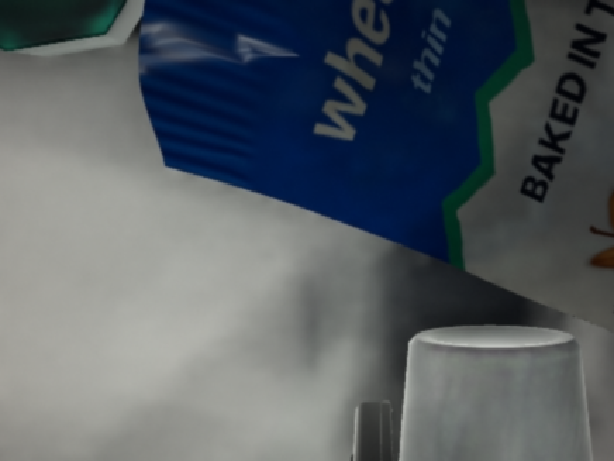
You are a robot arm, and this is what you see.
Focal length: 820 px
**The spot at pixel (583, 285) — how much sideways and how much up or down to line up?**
Right 0.010 metres, up 0.030 metres

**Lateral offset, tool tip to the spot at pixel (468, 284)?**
Left 0.010 metres

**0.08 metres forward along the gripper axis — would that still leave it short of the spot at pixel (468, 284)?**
No

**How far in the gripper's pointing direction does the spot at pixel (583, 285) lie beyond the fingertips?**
About 0.006 metres

